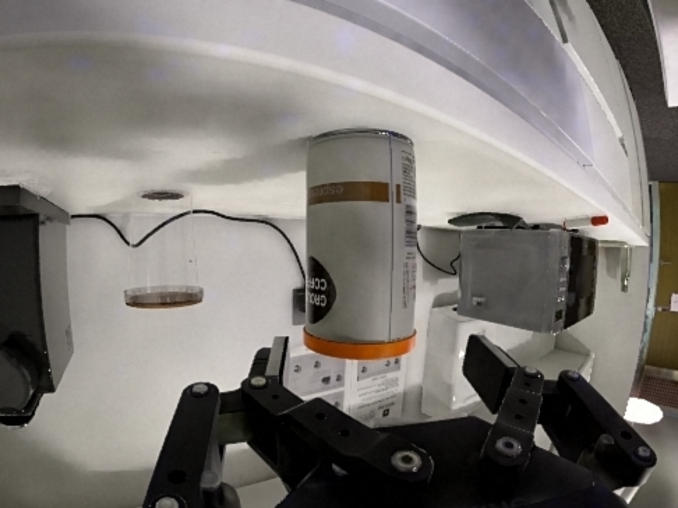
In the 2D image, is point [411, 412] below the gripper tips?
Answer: Yes.
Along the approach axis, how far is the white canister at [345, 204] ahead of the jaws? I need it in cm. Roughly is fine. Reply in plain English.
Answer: Along the gripper's pointing direction, the white canister at [345, 204] lies ahead of the fingertips by 4 cm.
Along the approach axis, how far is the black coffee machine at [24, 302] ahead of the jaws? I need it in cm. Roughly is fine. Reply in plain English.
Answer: Along the gripper's pointing direction, the black coffee machine at [24, 302] lies ahead of the fingertips by 12 cm.
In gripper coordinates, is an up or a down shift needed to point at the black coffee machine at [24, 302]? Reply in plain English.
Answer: To aim directly at the black coffee machine at [24, 302], the end effector must shift, in its own frame, down.
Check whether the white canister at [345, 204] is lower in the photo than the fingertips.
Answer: No.
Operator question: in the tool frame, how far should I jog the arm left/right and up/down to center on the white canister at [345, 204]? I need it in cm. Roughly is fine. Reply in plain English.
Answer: To line the gripper up with the white canister at [345, 204] in its own frame, it should move 1 cm to the left and 7 cm up.
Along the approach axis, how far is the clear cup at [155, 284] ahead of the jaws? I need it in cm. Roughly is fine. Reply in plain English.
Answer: Along the gripper's pointing direction, the clear cup at [155, 284] lies ahead of the fingertips by 19 cm.
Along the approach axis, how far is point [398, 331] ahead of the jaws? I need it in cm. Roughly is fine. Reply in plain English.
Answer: Along the gripper's pointing direction, point [398, 331] lies ahead of the fingertips by 3 cm.
